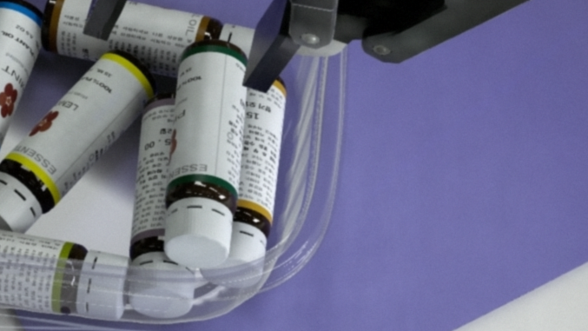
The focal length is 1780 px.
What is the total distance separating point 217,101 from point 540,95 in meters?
0.133

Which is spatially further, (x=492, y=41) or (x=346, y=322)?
(x=492, y=41)

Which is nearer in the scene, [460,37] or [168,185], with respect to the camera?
[168,185]

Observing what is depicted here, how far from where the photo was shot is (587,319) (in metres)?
0.609

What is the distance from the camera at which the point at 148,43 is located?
2.078ft

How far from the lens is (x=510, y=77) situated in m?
0.661

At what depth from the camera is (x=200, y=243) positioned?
1.867ft

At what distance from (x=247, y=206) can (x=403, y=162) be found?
0.072m

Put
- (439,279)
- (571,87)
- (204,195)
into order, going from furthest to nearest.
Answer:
(571,87), (439,279), (204,195)

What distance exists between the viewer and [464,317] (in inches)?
23.81

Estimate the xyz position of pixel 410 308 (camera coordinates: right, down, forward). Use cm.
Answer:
(3.9, 4.9, 60.6)

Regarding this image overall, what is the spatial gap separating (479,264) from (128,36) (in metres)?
0.148

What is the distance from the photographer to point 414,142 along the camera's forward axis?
0.643 meters

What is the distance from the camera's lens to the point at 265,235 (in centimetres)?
60.0

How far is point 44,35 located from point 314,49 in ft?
0.570

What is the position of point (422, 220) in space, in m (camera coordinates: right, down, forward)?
(0.045, 0.019, 0.625)

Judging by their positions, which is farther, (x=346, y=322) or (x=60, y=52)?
(x=60, y=52)

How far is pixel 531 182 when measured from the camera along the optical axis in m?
0.636

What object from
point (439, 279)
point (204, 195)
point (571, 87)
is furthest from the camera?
point (571, 87)

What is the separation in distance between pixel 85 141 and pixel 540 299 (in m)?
0.165

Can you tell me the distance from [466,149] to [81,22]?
0.145 m

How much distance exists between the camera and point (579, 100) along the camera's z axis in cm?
65.7

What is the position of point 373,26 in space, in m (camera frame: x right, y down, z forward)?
(0.021, -0.037, 0.472)
